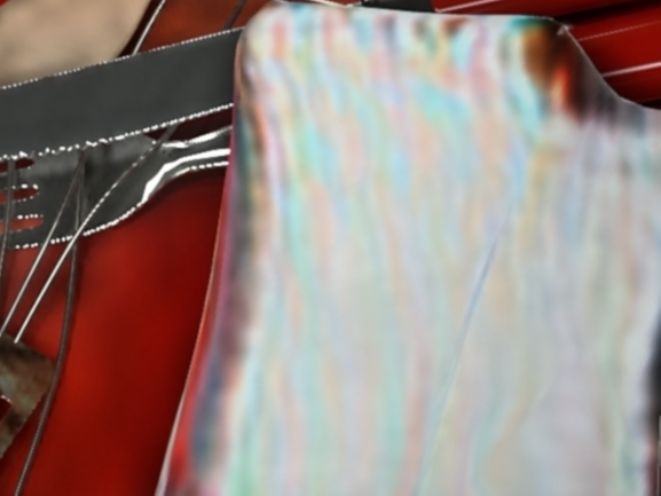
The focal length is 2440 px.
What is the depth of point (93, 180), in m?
0.514
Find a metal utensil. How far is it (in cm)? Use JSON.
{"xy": [72, 272], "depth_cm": 50.6}
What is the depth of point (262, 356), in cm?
47.5
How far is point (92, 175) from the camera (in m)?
0.514
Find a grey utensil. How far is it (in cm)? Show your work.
Location: (99, 109)
Edges: (50, 75), (68, 152)
Size in the image = √((68 - 50)² + (152 - 75)²) = 79 px
Physical size ≈ 1.7 cm
Depth = focal length × physical size / size in the image = 2440 × 1.7 / 79 = 52.5 cm
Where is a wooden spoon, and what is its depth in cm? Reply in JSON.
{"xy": [54, 12], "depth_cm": 52.4}
